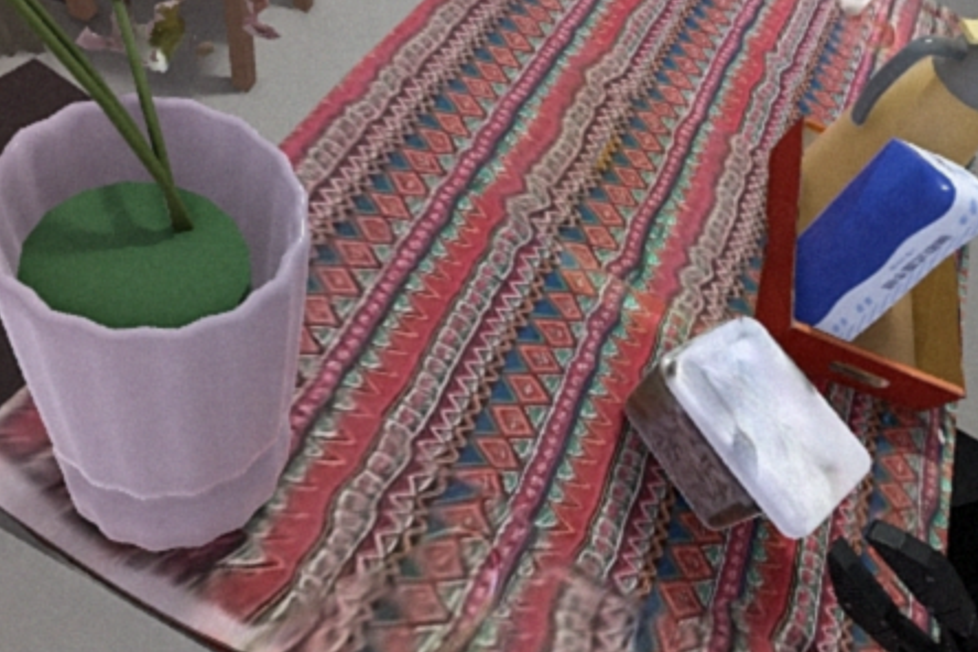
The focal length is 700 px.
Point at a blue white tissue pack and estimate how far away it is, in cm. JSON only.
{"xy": [926, 216], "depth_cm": 59.2}
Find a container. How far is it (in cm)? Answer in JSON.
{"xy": [650, 393], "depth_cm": 61.1}
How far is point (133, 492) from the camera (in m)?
0.414
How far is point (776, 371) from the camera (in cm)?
60.1
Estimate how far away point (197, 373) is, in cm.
32.9
